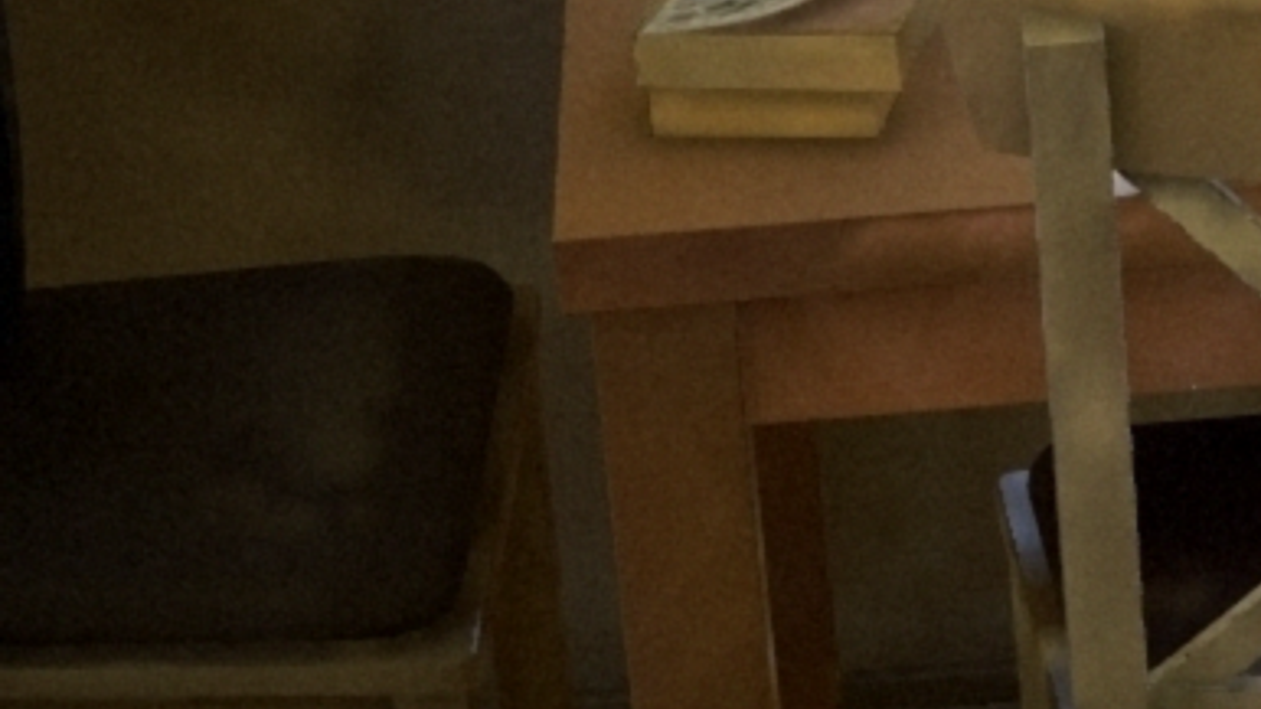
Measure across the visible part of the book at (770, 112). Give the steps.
True size ≈ 10.9 cm
Edge pixels: (646, 112), (891, 112)
Size in pixels = 891 - 646 = 245 px
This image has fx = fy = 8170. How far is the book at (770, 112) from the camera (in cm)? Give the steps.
Depth = focal length × true size / size in pixels = 8170 × 10.9 / 245 = 363.5 cm
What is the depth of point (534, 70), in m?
4.518
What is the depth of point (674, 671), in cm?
364.4
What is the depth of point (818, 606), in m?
4.534
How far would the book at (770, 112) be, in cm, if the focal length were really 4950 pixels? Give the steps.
Depth = focal length × true size / size in pixels = 4950 × 10.9 / 245 = 220.2 cm
